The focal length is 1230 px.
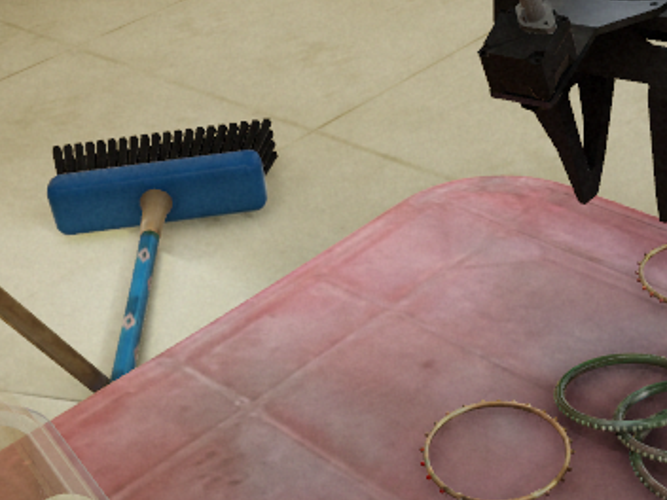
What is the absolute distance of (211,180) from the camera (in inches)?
59.12

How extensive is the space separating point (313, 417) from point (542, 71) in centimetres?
16.9

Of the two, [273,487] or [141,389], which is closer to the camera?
[273,487]

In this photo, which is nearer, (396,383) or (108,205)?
(396,383)

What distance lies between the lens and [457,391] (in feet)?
1.631

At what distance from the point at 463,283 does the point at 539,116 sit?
0.086 meters

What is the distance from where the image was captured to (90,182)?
1.510 metres

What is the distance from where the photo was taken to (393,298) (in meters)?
0.556

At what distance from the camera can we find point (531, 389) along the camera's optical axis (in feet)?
1.617

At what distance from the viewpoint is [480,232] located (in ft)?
1.947

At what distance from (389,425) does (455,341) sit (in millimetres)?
58

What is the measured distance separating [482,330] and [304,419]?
0.295 ft

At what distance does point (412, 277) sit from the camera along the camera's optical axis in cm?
56.8

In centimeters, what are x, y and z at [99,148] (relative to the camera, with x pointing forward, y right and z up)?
(159.7, -30.4, 13.2)

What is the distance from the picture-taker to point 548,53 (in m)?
0.420

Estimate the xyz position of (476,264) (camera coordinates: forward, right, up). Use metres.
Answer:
(0.571, 0.067, -0.007)

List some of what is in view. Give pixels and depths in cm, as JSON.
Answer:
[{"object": "blue broom", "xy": [97, 180], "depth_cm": 151.0}]

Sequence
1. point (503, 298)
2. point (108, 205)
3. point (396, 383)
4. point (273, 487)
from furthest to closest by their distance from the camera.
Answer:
point (108, 205), point (503, 298), point (396, 383), point (273, 487)
